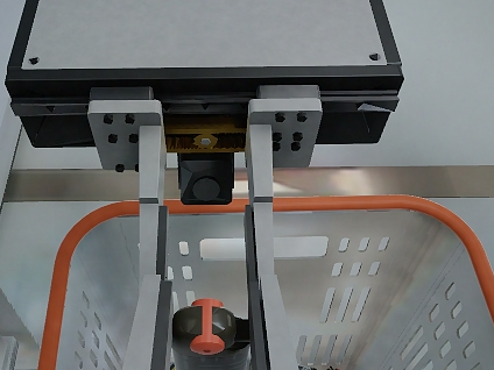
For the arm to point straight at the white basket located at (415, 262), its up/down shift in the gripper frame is 22.9 cm down.
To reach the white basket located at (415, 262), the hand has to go right.
